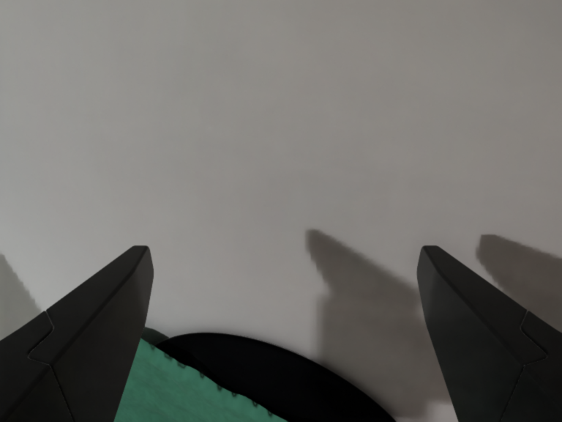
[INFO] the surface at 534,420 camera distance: 0.095 m.
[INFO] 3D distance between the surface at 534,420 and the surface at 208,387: 0.204 m.
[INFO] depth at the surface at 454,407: 0.129 m.
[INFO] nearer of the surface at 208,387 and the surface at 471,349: The surface at 471,349.
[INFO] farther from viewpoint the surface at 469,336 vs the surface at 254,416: The surface at 254,416.
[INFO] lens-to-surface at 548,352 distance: 0.100 m.
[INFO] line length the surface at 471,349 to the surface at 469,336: 0.003 m.
